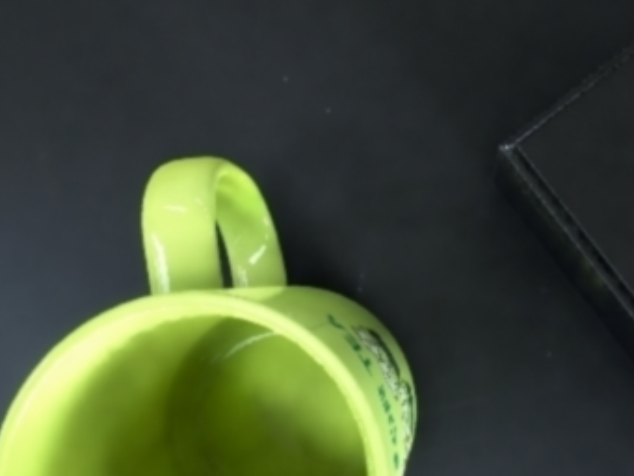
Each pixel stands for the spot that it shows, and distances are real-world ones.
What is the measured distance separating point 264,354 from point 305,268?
31 millimetres

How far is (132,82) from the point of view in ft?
0.913

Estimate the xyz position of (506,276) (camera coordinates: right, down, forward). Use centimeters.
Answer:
(6.5, 1.3, 24.9)

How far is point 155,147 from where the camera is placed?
0.276m

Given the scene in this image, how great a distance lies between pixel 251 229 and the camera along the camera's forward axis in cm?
24.3

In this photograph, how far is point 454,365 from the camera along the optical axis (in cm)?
25.2

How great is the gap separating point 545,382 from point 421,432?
0.045m

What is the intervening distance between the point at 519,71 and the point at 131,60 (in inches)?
5.39

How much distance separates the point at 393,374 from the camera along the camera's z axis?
21.2cm

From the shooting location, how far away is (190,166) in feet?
0.652

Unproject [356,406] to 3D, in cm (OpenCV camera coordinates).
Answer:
(0.9, 3.6, 16.2)

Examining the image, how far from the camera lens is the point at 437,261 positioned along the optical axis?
0.833 feet

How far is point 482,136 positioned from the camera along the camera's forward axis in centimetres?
25.2

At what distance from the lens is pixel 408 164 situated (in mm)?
257

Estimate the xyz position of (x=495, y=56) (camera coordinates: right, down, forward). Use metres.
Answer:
(0.062, -0.063, 0.252)

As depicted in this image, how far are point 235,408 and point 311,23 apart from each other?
0.439 ft
